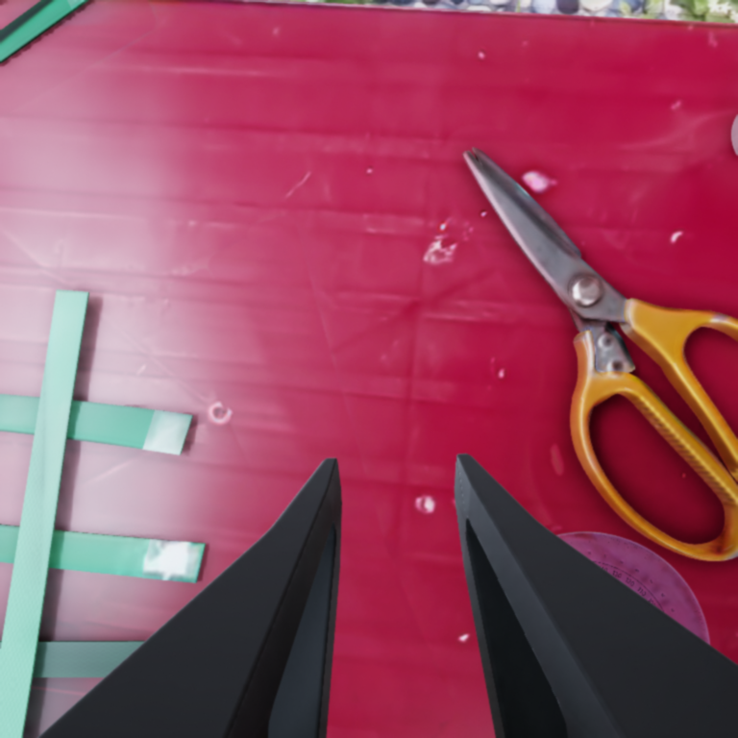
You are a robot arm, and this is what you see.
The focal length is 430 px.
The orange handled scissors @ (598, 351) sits thirteen centimetres from the gripper's fingertips.
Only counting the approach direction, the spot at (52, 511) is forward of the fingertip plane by six centimetres.
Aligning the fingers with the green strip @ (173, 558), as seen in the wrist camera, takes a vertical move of ten centimetres down.
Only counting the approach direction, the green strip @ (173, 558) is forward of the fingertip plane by four centimetres.
